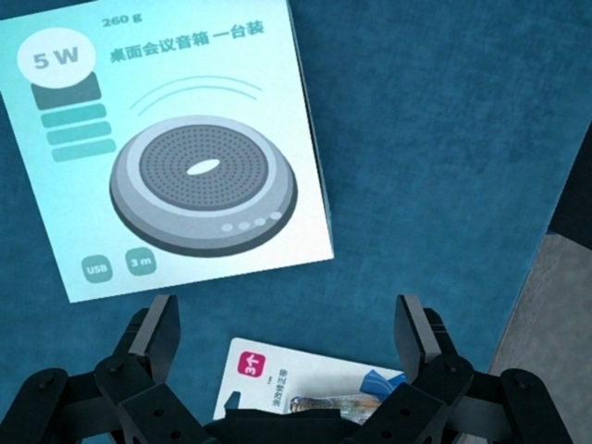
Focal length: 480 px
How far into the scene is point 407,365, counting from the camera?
The camera is 17 cm from point 407,365.

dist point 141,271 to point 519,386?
They're about 22 cm apart.

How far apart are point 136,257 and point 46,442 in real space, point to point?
About 17 cm.

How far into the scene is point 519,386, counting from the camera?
It's 13 cm away.

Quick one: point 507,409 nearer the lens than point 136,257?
Yes.

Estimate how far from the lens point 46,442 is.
Point 46,442 sits about 12 cm away.

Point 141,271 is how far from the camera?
Depth: 28 cm.

